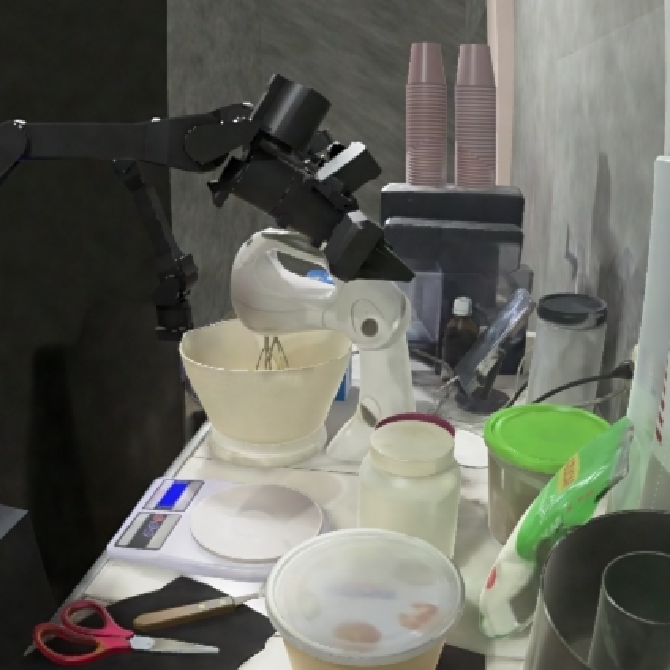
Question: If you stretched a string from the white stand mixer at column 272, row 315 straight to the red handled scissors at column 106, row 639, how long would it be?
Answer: approximately 0.451 meters

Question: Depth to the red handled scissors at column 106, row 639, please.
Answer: approximately 0.487 meters

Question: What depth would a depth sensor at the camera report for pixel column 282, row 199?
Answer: approximately 0.599 meters

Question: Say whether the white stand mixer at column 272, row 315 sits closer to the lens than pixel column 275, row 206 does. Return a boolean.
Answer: false

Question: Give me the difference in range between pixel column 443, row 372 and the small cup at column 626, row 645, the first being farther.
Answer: approximately 0.658 meters

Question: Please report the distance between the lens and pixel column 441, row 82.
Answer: approximately 1.095 meters

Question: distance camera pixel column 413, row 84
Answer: approximately 1.097 meters

